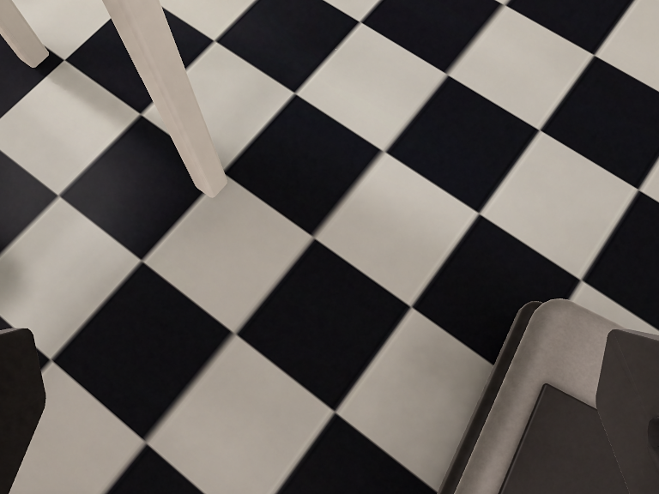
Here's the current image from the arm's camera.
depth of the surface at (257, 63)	120.0 centimetres
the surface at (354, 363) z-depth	98.9 centimetres
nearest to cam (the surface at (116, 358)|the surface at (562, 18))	the surface at (116, 358)
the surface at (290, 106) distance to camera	116.4 centimetres
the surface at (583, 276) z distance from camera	104.0 centimetres
